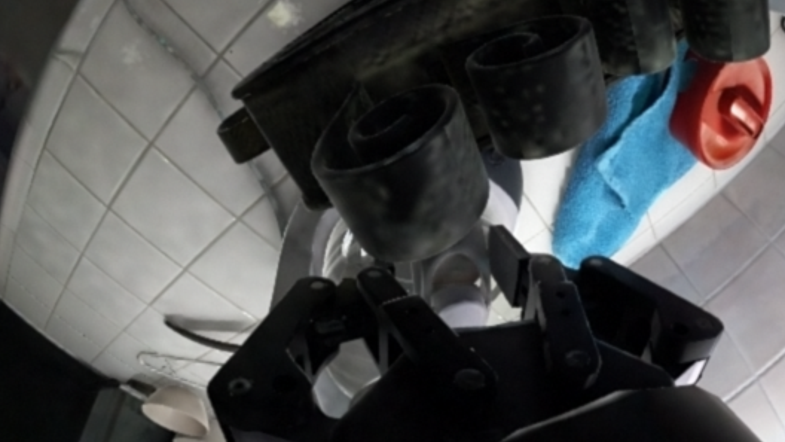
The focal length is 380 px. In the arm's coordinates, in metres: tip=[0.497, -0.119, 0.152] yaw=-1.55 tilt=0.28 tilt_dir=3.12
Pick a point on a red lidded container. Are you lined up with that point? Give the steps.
Red lidded container: pixel (742, 95)
Where the gripper would land: (420, 174)
Offset right in the picture ≈ 0.307 m
Offset up in the picture ≈ 0.056 m
Picture right, in the arm's axes = (cos(yaw), sin(yaw)) = (cos(-1.55), sin(-1.55)) = (0.021, -1.000)
Picture up, in the arm's axes = (-sin(yaw), cos(yaw)) = (1.000, 0.021)
Move = offset right × picture right + offset up × picture up = 0.307 × (0.021, -1.000) + 0.056 × (1.000, 0.021) = (0.062, -0.306) m
Goal = tip + move = (0.497, -0.119) + (0.062, -0.306) = (0.559, -0.425) m
Distance to move = √(0.062² + (-0.306)²) = 0.312 m
Lined up (within 0.02 m)? 0.312 ≥ 0.02, so no
